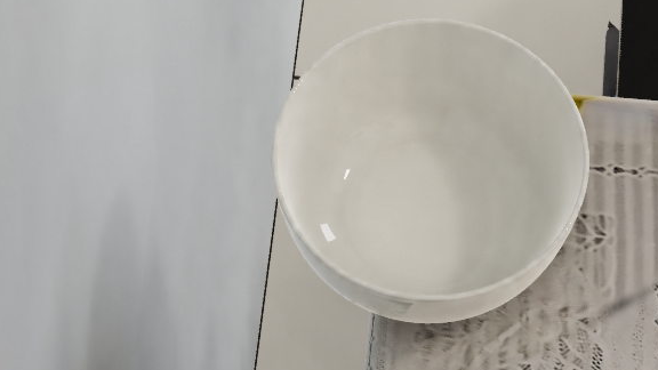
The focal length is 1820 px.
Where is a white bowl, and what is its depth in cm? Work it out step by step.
Location: (404, 194)
Endpoints: (319, 57), (538, 276)
Size in pixels = √((538 − 319)² + (276 − 57)²) = 310 px
Actual size ≈ 13.0 cm
Depth = focal length × actual size ÷ size in pixels = 1820 × 13.0 ÷ 310 = 76.3 cm
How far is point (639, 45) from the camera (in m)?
1.37
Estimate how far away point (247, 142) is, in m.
1.35
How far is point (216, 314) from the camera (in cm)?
125.4
